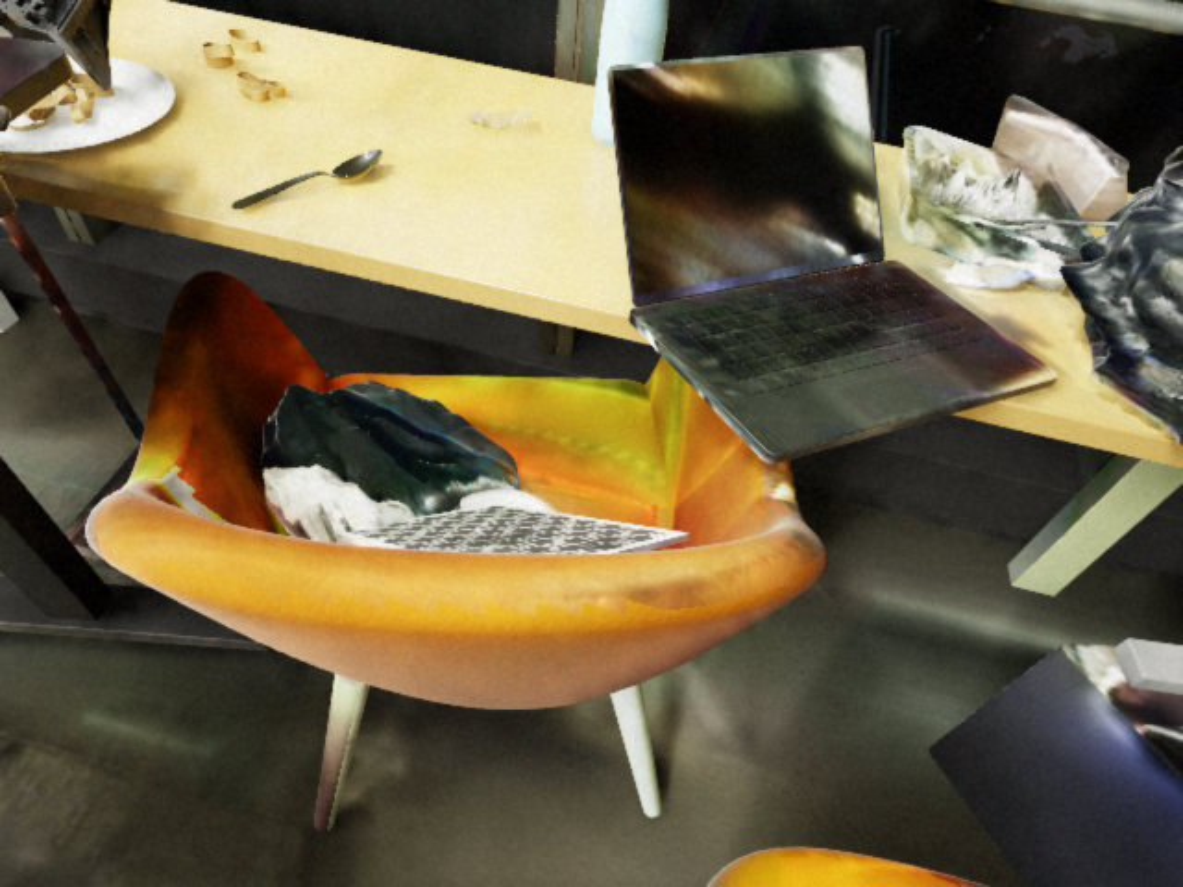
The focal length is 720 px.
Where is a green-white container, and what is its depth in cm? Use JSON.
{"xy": [941, 172], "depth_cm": 79.0}
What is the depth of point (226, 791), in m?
1.008
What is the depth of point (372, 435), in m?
0.802
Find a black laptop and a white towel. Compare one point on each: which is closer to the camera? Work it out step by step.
Black laptop: pixel (803, 357), depth ≈ 59.3 cm
White towel: pixel (313, 514), depth ≈ 70.4 cm
Comparison: 59.3 < 70.4
Answer: black laptop
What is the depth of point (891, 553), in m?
1.389
